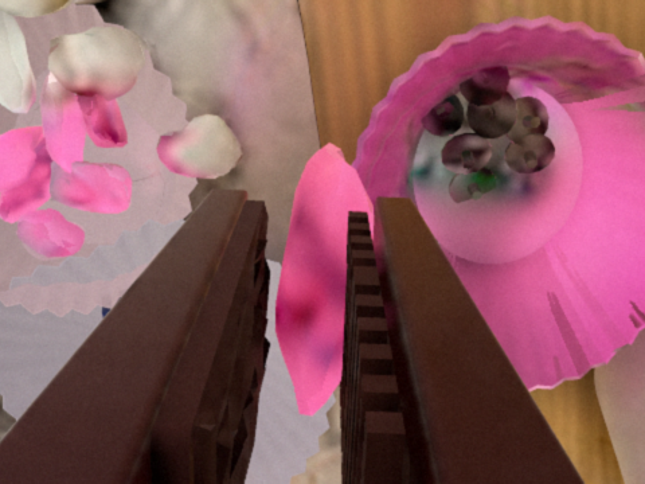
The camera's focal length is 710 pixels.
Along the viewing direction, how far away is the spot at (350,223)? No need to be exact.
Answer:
It's 7cm away.
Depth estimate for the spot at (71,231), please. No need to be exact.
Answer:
17cm or so.
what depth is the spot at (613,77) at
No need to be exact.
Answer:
Roughly 15cm.
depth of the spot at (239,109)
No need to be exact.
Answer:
Its depth is about 17cm.
